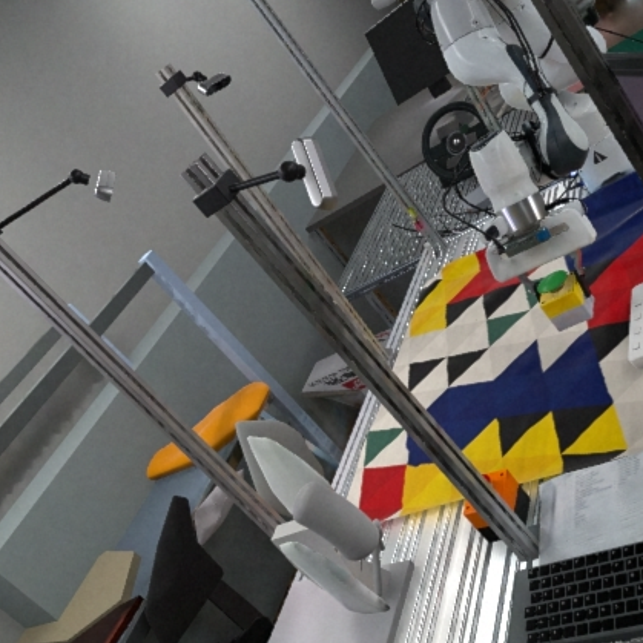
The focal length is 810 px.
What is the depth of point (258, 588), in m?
2.83
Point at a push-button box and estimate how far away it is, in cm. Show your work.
Location: (565, 293)
Edges: (545, 276), (582, 322)
Apparent size = √((582 − 545)² + (322 − 276)²) = 59 px
Physical size ≈ 10.6 cm
Distance from the camera = focal length × physical size ÷ apparent size = 810 × 10.6 ÷ 59 = 145.5 cm
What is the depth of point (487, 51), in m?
1.48
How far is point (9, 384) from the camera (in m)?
2.47
